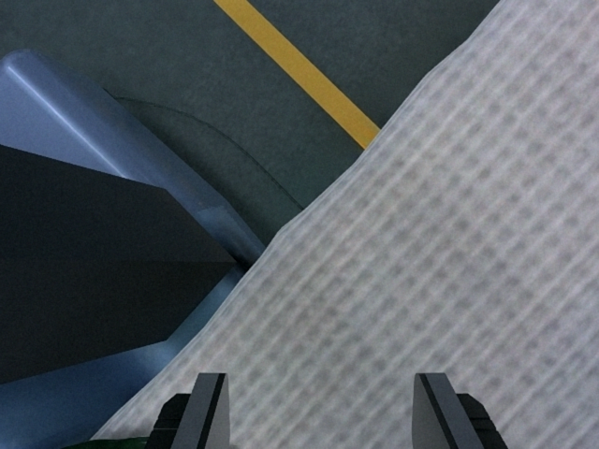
How much extra distance from the camera does the spot at (x=333, y=270) have compared with the spot at (x=448, y=441)?
Options: 6.0 in | 1.5 in | 11.8 in | 3.0 in

6.0 in

Under 20 in from the camera, the spot at (x=386, y=201)?
Options: No | Yes

Yes

Camera distance of the spot at (x=180, y=176)?
Options: 144.7 in | 88.1 in | 53.6 in | 32.7 in

32.7 in

Is the spot at (x=128, y=281) nearer to the point the photo was taken from than the spot at (x=539, y=352)?
Options: No | Yes

No

In the actual world, the spot at (x=479, y=397) is how far from the spot at (x=386, y=201)?
Options: 3.7 in | 6.3 in

3.7 in

Let me know the depth of the spot at (x=479, y=397).
Options: 9.8 in | 6.6 in | 4.5 in

9.8 in

How much distance lies between the spot at (x=180, y=176) and the spot at (x=128, y=281), point to point?
Options: 20.0 in | 13.0 in

13.0 in

The spot at (x=539, y=352) is how far from the spot at (x=448, y=441)?
Options: 10.5 in | 5.8 in

5.8 in

